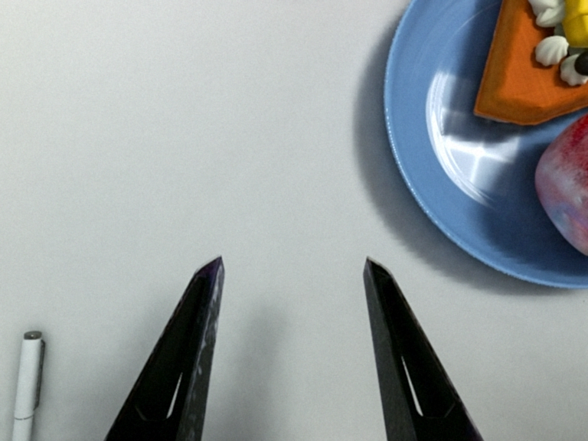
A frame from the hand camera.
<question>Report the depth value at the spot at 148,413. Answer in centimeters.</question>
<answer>It's 9.1 centimeters away.</answer>
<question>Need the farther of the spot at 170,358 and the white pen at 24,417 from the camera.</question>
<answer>The white pen at 24,417 is more distant.</answer>
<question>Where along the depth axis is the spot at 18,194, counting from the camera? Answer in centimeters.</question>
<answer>Roughly 22.8 centimeters.</answer>
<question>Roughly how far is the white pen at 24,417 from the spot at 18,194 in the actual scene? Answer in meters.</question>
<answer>Somewhere around 0.131 meters.</answer>
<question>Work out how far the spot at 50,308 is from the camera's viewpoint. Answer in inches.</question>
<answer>8.8 inches, roughly.</answer>
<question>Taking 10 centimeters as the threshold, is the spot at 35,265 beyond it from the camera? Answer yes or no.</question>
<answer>yes</answer>
